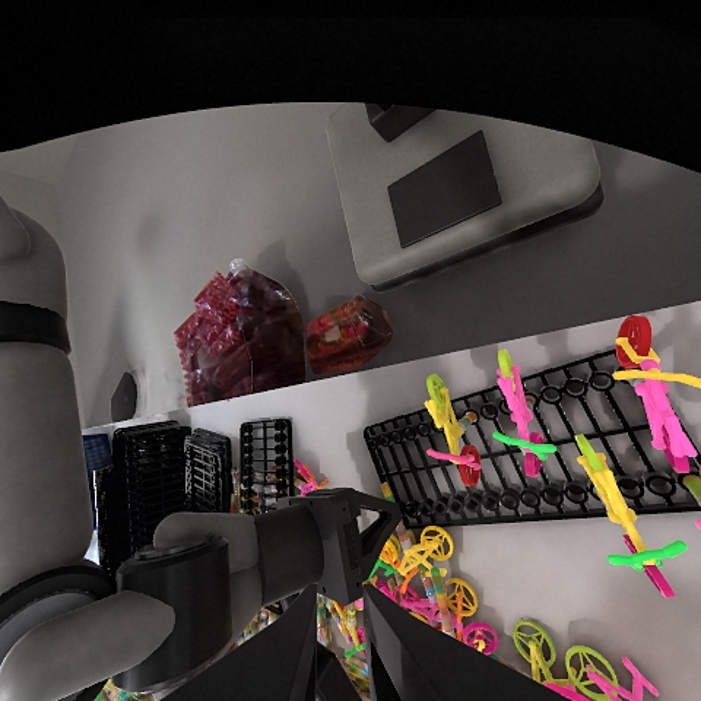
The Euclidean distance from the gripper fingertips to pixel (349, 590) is 127 mm.
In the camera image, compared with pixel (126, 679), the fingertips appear higher.
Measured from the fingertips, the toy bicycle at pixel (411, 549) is 228 mm away.
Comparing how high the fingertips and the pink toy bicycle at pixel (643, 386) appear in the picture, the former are lower.
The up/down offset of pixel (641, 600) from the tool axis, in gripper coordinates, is 79 mm down.
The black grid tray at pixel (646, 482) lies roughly 226 mm from the fingertips.
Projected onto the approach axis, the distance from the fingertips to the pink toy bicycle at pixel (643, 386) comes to 53 mm.
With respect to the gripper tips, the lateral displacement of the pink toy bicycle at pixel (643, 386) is 159 mm right.
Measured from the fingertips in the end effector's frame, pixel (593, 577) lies 192 mm right, 72 mm down and 133 mm forward.
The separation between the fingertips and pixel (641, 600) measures 255 mm.
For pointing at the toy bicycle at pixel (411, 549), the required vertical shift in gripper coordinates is down.
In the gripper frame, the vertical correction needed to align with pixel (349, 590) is 65 mm down.
